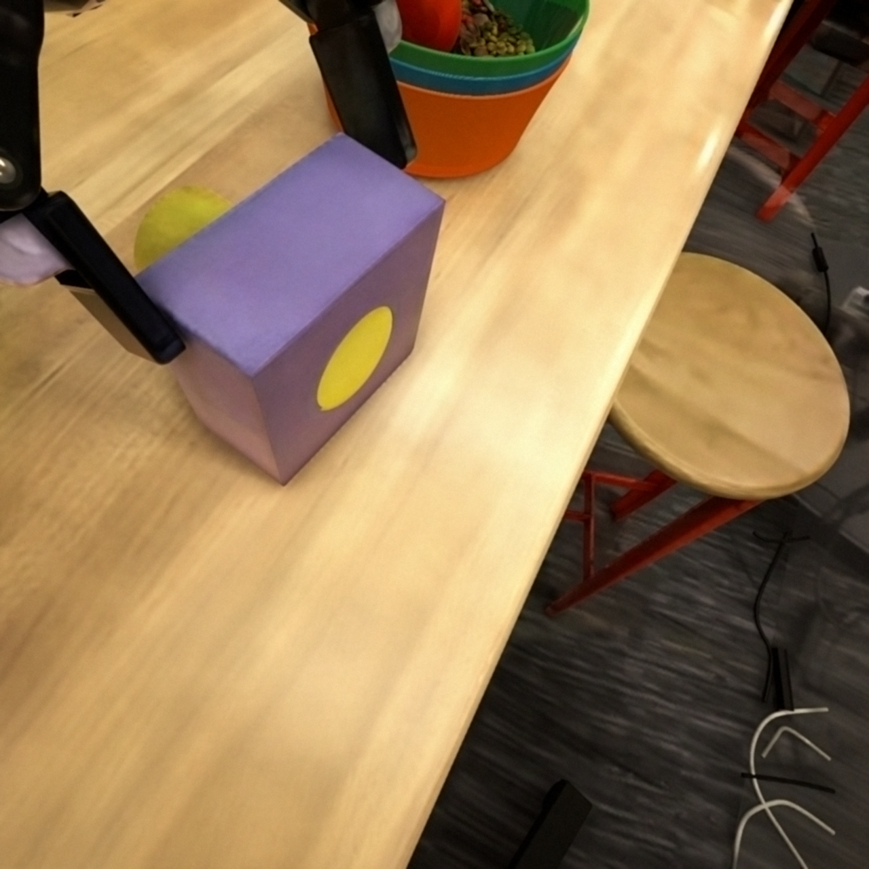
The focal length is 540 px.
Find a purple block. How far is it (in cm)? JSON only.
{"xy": [290, 318], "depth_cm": 12.4}
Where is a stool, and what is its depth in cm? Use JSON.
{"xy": [738, 366], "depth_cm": 64.8}
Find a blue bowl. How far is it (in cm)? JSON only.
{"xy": [510, 86], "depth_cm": 21.2}
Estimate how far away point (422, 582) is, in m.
0.180
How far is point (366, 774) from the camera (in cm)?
15.5
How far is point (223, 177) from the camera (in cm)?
24.0
